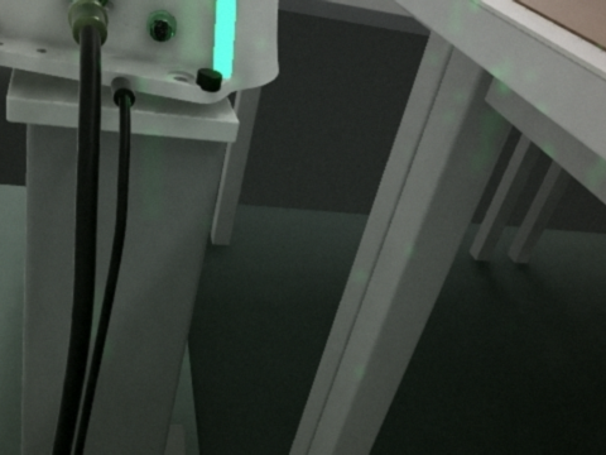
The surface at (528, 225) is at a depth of 159.7 centimetres.
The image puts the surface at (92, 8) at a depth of 31.3 centimetres.
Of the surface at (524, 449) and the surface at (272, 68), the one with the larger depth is the surface at (524, 449).
